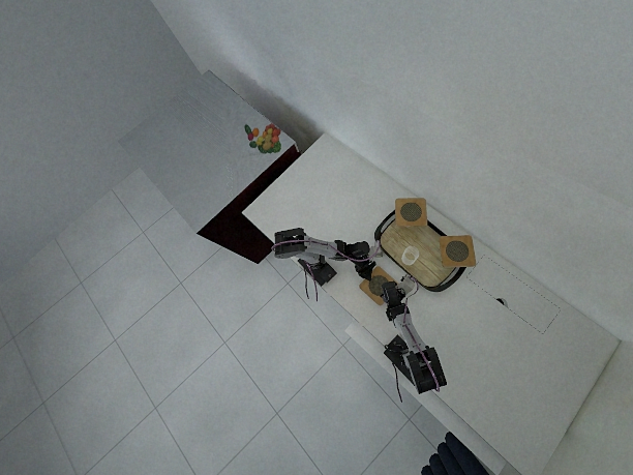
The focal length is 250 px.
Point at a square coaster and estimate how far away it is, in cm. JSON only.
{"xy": [418, 210], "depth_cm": 121.6}
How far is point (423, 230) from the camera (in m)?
1.315
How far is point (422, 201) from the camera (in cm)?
122.8
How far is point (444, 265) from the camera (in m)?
1.132
